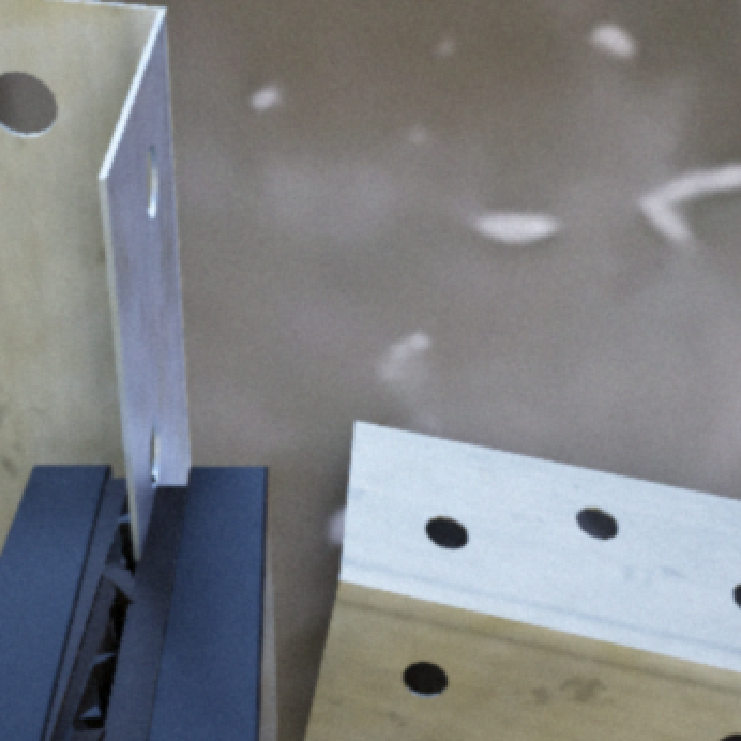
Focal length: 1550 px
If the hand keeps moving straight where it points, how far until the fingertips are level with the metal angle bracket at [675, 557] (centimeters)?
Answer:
5.7 centimeters
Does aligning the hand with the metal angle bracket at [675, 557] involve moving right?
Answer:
yes
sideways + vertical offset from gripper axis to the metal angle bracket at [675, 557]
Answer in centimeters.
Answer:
right: 5.9 centimeters, then down: 3.8 centimeters
